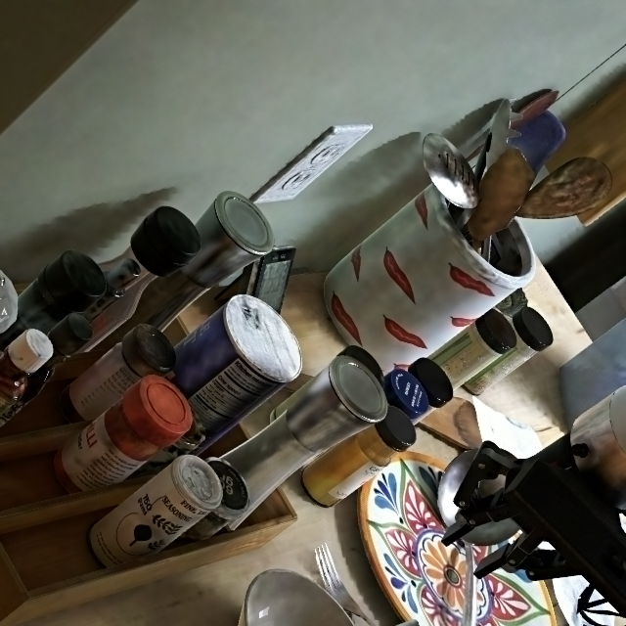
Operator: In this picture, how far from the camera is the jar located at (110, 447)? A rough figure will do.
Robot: The jar located at (110, 447) sits about 1.7 m away.
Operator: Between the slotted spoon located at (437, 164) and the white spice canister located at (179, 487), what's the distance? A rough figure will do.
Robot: Looks like 0.5 m.
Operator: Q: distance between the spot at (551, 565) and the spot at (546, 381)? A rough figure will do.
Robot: About 0.7 m.
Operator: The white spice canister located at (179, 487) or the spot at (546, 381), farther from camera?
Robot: I'd go with the spot at (546, 381).
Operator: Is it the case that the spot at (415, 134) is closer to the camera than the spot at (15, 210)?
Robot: No.
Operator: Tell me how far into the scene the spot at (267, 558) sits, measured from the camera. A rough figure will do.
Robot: That's 1.9 m.
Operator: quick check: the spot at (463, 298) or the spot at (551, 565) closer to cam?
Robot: Going with the spot at (551, 565).
